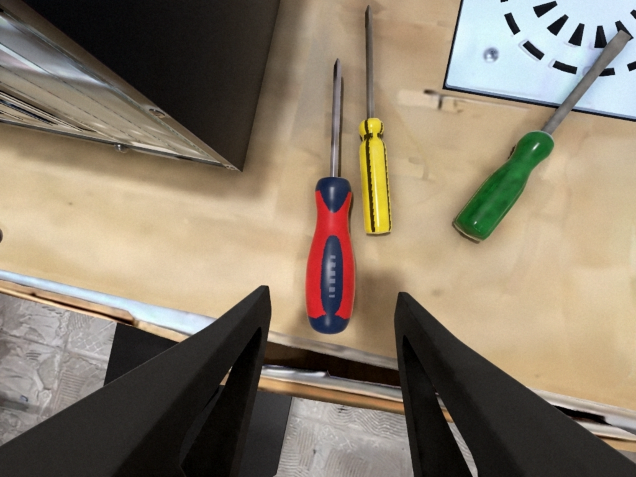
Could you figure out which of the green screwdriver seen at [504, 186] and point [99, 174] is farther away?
point [99, 174]

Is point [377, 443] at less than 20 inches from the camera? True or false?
false

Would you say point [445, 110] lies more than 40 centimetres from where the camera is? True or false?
false

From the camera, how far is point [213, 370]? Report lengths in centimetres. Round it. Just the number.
6

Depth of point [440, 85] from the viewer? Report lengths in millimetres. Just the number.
188

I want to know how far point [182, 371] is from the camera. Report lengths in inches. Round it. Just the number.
2

